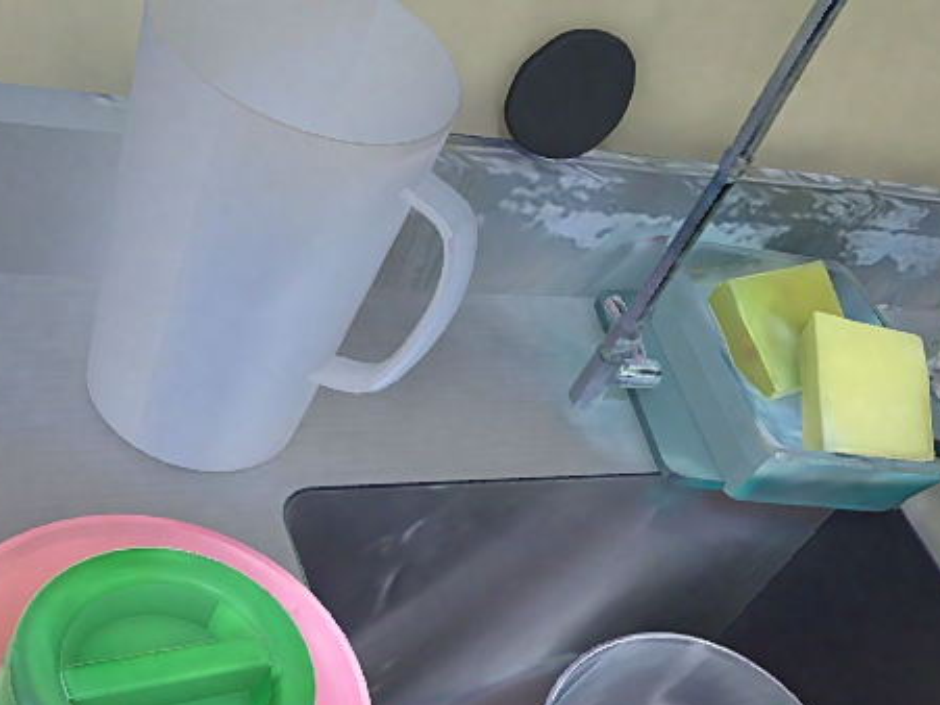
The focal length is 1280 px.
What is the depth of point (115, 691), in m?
0.500
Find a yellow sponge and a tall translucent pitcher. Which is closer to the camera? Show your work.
Yellow sponge: pixel (888, 384), depth ≈ 82.3 cm
Tall translucent pitcher: pixel (209, 328), depth ≈ 58.5 cm
Depths: 58.5 < 82.3
Closer: tall translucent pitcher
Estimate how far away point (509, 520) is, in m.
0.791
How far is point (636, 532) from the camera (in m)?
0.861
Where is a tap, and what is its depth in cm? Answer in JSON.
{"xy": [772, 96], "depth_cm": 64.4}
